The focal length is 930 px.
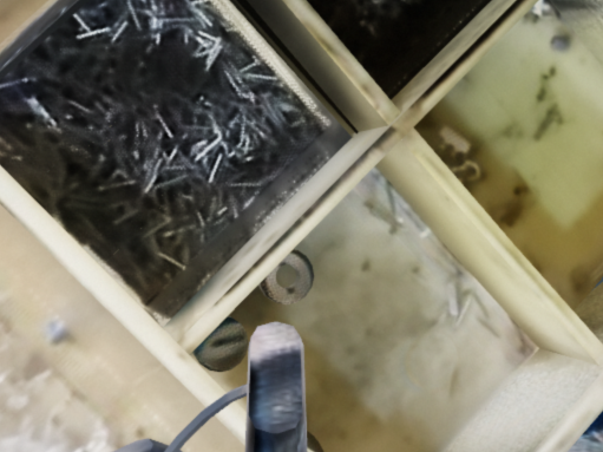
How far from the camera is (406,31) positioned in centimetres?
26.4

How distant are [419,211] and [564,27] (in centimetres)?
7.4

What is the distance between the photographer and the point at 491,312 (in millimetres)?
284

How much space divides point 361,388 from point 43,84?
124mm

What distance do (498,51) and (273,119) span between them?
0.07m

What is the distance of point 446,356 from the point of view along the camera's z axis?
28.0 cm

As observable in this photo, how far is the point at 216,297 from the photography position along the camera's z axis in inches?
9.05

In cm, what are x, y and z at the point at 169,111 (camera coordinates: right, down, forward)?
(-3.5, -3.1, 24.8)

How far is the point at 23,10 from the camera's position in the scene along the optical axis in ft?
0.69

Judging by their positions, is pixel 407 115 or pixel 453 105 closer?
pixel 407 115

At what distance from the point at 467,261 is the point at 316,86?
68mm

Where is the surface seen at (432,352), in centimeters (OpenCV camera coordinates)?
(3.9, 3.7, 27.9)

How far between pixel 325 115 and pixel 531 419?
102 mm

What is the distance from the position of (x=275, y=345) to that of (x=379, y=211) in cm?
16.3

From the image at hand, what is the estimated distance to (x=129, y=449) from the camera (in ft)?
0.42

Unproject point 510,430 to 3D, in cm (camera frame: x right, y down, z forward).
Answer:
(5.9, 5.7, 26.5)

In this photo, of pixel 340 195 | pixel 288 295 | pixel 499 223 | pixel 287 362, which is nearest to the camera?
pixel 287 362

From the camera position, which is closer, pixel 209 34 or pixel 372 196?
pixel 209 34

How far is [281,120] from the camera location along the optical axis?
0.841 feet

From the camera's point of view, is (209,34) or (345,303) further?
(345,303)

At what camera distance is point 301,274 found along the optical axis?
0.26 metres

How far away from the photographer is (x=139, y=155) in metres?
0.25

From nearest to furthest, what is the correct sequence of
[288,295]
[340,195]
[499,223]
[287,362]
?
[287,362] → [340,195] → [288,295] → [499,223]
